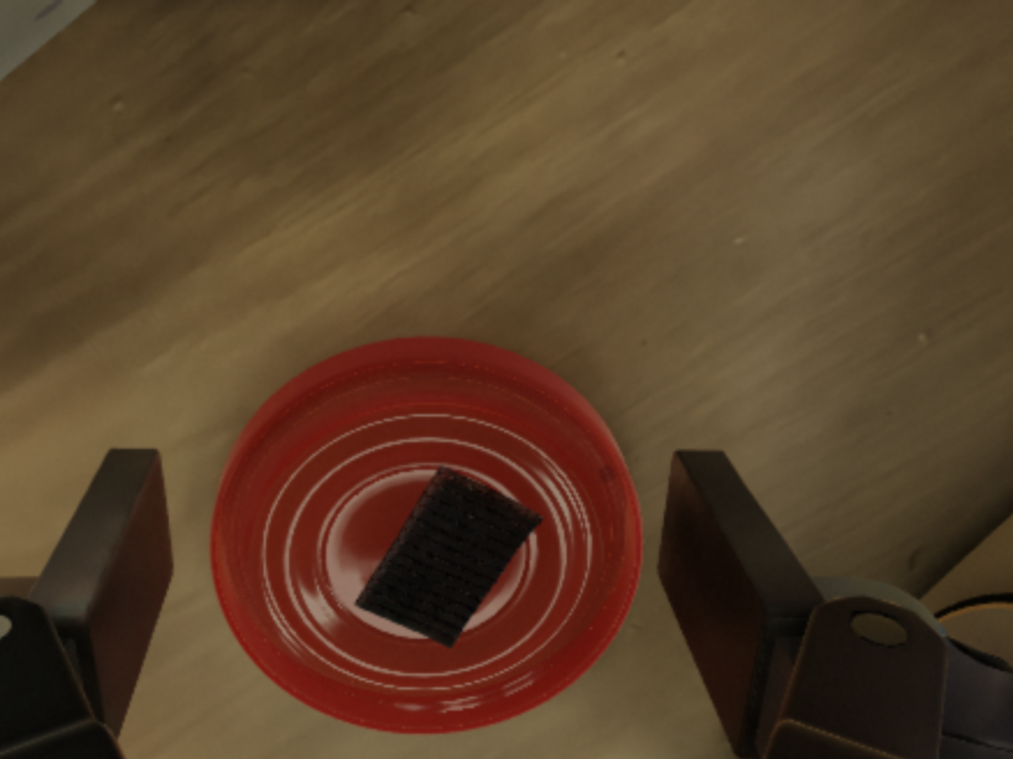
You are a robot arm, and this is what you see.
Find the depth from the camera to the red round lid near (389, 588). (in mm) Roughly 202 mm.
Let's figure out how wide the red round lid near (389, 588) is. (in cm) 8.8 cm, roughly.
